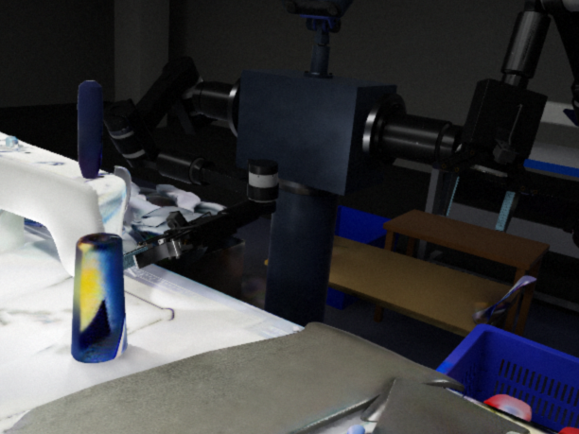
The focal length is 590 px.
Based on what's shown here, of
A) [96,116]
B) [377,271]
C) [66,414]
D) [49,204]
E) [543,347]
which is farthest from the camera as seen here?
[377,271]

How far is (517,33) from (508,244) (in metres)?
1.654

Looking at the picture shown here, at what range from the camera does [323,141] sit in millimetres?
1265

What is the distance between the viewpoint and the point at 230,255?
75.80 inches

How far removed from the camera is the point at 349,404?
0.751 meters

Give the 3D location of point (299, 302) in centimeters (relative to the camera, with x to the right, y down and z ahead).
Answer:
(2.4, 20.5, 142.8)

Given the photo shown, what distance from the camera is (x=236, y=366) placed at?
0.813 metres

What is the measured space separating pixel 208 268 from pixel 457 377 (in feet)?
2.898

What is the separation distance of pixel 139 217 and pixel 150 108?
0.370 meters

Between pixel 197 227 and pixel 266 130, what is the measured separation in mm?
393

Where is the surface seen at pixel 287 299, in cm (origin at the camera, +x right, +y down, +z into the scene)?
(-0.6, 19.9, 143.0)

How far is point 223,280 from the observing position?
1931 millimetres

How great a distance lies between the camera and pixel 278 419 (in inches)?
27.89

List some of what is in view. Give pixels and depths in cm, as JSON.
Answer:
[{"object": "blue plastic basket", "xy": [483, 340], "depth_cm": 135.6}, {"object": "blue tapered cylinder", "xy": [108, 294], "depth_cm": 79.7}]

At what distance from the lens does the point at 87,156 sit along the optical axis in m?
0.829

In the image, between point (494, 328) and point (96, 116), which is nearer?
point (96, 116)

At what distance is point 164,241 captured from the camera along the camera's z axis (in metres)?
1.001

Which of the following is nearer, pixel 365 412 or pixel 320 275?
pixel 365 412
